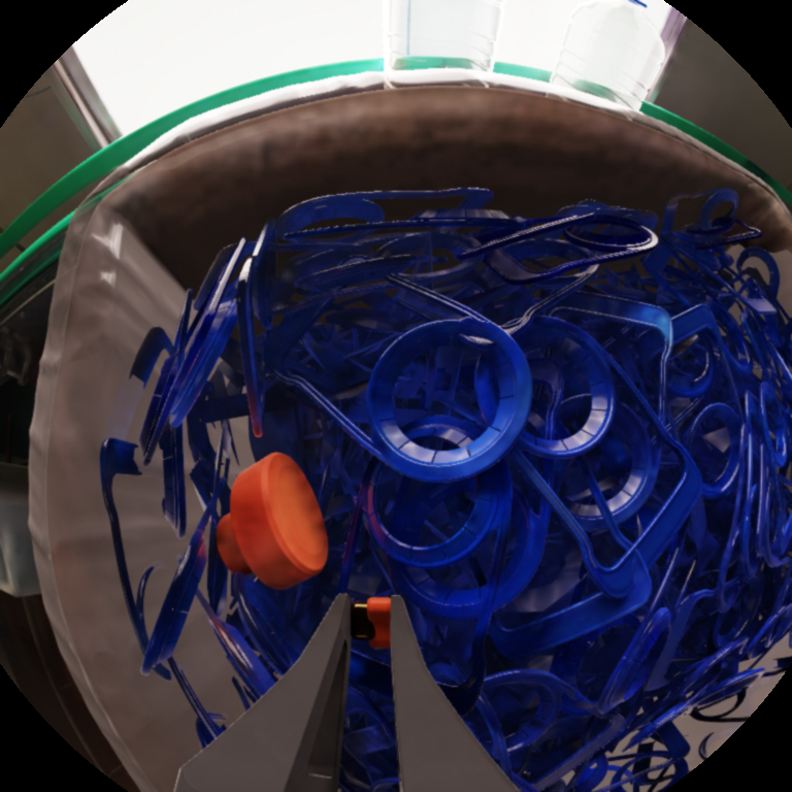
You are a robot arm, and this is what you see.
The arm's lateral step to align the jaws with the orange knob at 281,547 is 0.032 m left.
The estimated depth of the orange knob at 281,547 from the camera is 0.103 m.
